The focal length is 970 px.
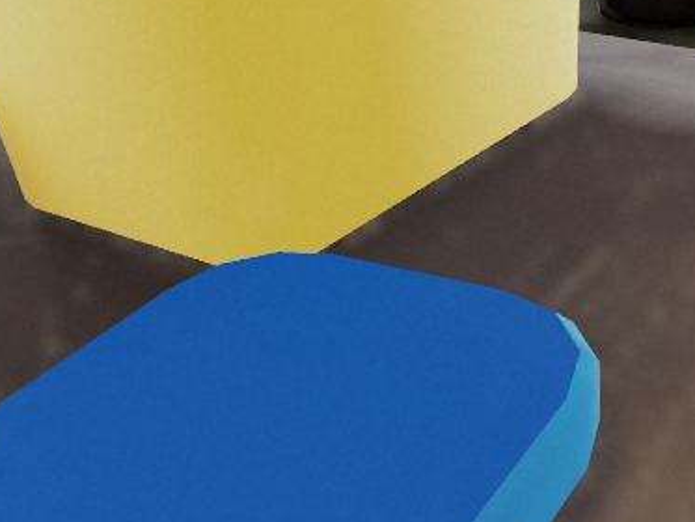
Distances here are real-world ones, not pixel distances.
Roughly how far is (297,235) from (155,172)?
45mm

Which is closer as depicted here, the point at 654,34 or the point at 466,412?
the point at 466,412

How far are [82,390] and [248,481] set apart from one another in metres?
0.05

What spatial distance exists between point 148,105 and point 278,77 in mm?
39

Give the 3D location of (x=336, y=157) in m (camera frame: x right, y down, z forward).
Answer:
(-0.003, -0.029, 0.277)

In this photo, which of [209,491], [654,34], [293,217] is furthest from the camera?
[654,34]

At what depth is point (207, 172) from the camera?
265 mm

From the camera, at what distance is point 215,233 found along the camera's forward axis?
0.909ft

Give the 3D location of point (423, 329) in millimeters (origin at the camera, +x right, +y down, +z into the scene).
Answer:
(16, 15, 207)

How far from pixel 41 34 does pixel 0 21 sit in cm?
2.0

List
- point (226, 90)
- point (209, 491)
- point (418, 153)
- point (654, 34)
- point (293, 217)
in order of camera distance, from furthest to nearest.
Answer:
point (654, 34) → point (418, 153) → point (293, 217) → point (226, 90) → point (209, 491)

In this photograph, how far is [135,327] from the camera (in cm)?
22.6

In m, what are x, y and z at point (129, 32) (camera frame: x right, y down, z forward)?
(-0.057, -0.059, 0.255)

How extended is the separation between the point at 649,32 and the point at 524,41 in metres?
0.30

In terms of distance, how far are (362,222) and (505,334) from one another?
0.332 ft

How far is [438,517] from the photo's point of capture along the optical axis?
6.26 inches

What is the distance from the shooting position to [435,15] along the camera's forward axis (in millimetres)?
291

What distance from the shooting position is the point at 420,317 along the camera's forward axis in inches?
8.31

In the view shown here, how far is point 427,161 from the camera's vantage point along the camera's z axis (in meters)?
0.31

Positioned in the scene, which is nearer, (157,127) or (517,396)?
(517,396)

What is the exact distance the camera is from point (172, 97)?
257mm

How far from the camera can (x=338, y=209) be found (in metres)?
0.28

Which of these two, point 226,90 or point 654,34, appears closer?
point 226,90
